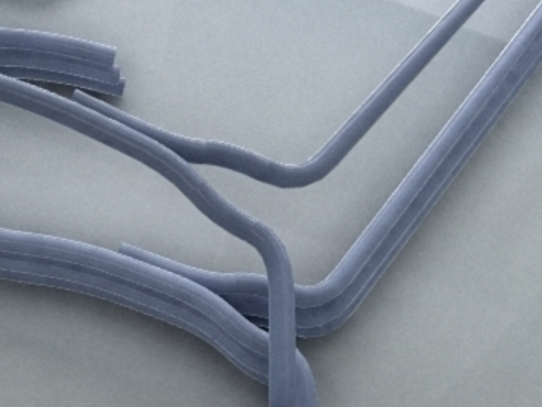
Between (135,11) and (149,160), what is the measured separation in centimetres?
10.4

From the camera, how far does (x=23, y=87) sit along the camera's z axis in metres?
0.182

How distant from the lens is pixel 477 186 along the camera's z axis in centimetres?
27.0

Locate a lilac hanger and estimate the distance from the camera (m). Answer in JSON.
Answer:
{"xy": [450, 178], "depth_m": 0.264}

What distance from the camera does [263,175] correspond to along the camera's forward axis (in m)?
0.193

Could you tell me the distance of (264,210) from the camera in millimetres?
251

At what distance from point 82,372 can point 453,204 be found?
0.351ft

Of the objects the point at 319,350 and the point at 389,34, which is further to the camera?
the point at 389,34

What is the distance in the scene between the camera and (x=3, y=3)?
10.54 inches

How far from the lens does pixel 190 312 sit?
221 mm

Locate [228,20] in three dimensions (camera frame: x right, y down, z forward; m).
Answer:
(-0.012, -0.052, 0.282)

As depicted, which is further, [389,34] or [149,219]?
[389,34]

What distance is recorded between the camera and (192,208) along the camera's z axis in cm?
24.7

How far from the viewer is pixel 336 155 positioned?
20.0cm

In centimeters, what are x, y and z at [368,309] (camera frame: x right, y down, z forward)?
(2.4, 2.6, 24.3)

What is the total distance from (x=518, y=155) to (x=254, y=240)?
12.0 centimetres

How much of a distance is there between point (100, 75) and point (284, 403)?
11.5 cm
